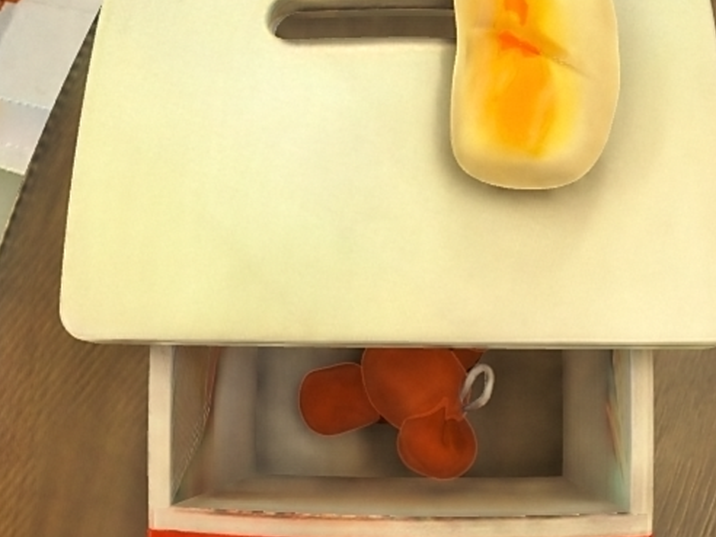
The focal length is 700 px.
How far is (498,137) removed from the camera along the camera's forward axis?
0.12 meters

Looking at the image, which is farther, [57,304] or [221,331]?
[57,304]

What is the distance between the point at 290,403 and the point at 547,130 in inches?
5.58

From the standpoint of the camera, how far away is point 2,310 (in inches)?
10.57

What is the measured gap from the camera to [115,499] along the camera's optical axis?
250 mm

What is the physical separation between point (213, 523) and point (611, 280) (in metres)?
0.10

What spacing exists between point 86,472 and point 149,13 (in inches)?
6.98

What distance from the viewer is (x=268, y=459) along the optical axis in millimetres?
228

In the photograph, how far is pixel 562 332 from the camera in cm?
13.4

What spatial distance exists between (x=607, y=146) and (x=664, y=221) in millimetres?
20

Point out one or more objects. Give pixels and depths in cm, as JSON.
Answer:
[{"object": "yellow bread roll", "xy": [526, 77], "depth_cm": 12.1}, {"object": "orange plush toy", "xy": [328, 400], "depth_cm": 21.4}]

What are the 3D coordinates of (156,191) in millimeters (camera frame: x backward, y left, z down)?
(-148, 44, -17)

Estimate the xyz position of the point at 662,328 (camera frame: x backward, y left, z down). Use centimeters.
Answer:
(-13.2, -6.1, 1.2)

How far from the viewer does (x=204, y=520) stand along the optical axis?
0.480 ft

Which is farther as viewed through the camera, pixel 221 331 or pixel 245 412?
pixel 245 412

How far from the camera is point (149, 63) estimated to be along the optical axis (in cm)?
15.4

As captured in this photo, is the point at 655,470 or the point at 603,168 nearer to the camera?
the point at 603,168

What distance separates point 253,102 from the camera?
0.491ft
